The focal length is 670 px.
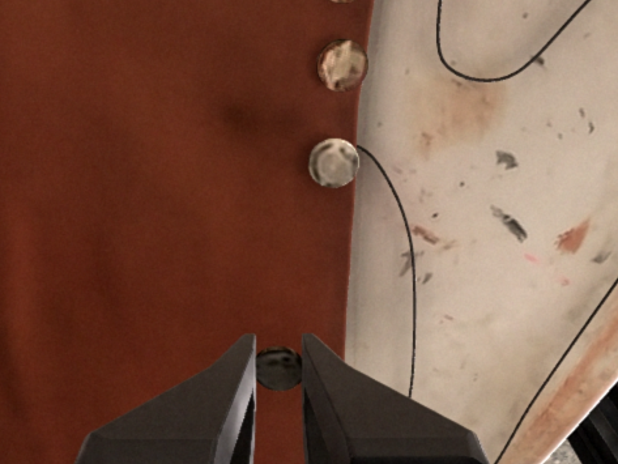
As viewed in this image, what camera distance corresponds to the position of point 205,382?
121 mm

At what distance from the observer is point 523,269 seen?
0.698 ft

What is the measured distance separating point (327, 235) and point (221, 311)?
0.04 m

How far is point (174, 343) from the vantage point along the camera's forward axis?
20.6 cm

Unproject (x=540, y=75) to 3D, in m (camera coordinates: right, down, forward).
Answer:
(0.064, -0.043, 0.188)

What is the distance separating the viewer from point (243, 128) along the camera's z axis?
0.599ft

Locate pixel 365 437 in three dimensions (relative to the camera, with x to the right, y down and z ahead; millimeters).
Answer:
(8, 28, 94)

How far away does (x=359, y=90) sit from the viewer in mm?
179

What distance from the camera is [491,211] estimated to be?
8.03 inches

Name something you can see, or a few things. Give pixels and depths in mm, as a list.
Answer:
- small round disc (282, 361): 166 mm

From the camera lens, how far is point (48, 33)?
16.7 centimetres

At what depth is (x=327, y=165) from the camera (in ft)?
0.60

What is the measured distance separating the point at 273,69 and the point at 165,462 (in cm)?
11.3

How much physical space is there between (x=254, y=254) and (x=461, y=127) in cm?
7.0

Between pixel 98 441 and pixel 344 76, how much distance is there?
115 mm

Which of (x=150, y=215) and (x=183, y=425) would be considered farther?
(x=150, y=215)

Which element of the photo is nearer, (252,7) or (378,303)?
(252,7)

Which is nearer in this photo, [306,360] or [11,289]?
[306,360]
